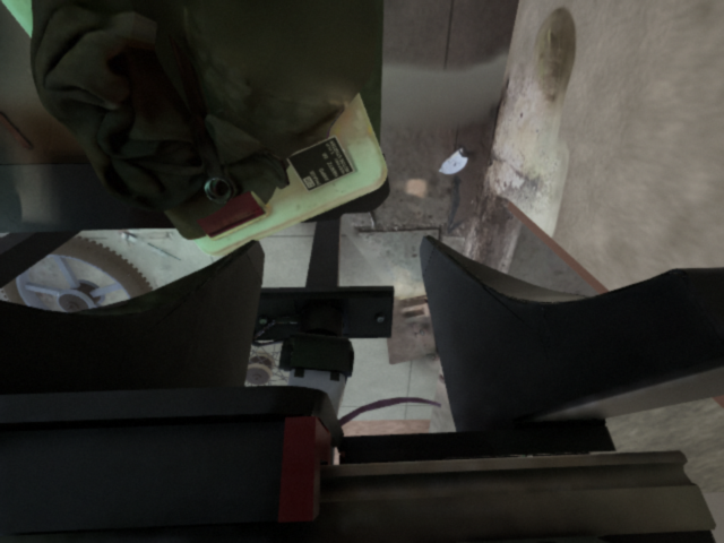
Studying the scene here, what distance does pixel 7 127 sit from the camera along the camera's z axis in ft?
1.260

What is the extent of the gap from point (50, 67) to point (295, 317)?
14.32 inches

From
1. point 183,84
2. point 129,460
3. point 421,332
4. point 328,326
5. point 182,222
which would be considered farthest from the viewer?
point 421,332

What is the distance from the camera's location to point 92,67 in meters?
0.223

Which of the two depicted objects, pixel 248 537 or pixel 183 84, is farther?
pixel 183 84

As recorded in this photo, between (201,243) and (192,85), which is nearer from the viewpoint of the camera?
(192,85)

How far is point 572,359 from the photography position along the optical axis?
0.056m

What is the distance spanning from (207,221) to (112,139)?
0.101 meters

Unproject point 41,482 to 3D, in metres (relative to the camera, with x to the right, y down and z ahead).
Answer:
(-0.026, 0.017, 0.028)

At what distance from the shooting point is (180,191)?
0.310 meters

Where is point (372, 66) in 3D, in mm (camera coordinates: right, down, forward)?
(9, -165, 277)

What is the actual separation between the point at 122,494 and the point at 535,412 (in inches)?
2.68

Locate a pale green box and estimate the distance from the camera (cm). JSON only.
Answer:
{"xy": [343, 160], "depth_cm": 31.6}

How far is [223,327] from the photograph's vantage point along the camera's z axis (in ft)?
0.354

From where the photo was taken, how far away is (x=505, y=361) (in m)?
0.080

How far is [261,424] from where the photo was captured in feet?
0.101

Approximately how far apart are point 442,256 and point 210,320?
0.077m

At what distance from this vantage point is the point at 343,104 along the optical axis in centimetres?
28.5
